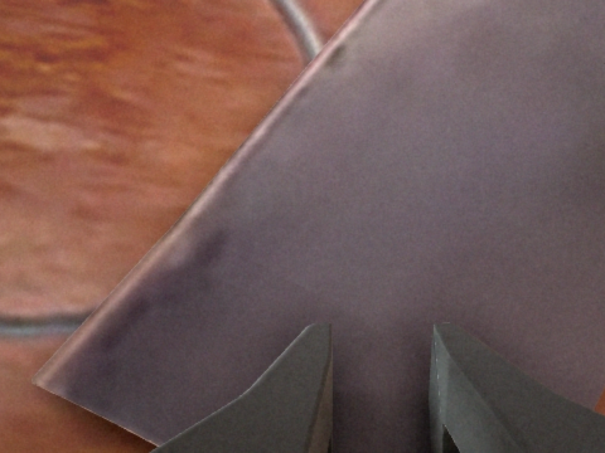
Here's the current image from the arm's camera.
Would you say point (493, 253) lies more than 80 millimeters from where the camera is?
Yes
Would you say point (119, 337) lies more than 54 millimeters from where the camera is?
Yes
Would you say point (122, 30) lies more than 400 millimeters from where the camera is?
No
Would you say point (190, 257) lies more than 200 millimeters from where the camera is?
No
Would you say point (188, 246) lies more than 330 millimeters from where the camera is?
No
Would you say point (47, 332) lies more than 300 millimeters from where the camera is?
No
